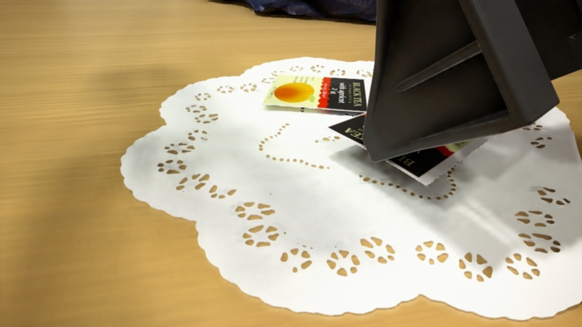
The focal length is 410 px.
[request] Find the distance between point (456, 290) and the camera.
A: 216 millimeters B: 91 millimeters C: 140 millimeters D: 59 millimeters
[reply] C: 140 millimeters
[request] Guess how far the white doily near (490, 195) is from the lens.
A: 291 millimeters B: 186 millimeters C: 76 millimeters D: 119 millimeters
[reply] B: 186 millimeters
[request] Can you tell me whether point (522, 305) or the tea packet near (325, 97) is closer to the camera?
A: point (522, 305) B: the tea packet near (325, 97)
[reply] A: point (522, 305)
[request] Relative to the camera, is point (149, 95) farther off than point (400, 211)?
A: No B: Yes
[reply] B: Yes
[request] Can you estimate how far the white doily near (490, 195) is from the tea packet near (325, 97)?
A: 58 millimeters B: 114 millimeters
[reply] B: 114 millimeters
